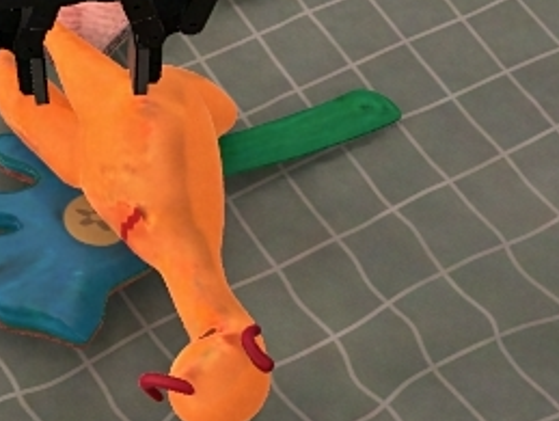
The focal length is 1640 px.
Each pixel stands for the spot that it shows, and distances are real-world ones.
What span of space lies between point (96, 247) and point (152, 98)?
0.09 meters

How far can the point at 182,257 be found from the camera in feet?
2.65

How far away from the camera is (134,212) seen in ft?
2.68

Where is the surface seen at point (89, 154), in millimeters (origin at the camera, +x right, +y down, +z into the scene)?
(-97, -29, 834)

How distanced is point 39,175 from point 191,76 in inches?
3.83

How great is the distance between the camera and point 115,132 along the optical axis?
2.711ft

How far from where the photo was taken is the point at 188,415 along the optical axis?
770 millimetres

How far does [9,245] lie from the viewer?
85.2 centimetres

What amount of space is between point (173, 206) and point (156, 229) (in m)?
0.01

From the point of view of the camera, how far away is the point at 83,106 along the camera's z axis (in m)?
0.84

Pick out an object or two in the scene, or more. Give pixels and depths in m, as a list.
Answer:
- orange rubber chicken (162, 193): 0.814 m

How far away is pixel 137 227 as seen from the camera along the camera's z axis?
2.687 feet

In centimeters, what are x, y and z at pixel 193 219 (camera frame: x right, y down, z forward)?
(-4.3, 0.4, 81.4)

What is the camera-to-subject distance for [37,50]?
2.448 ft
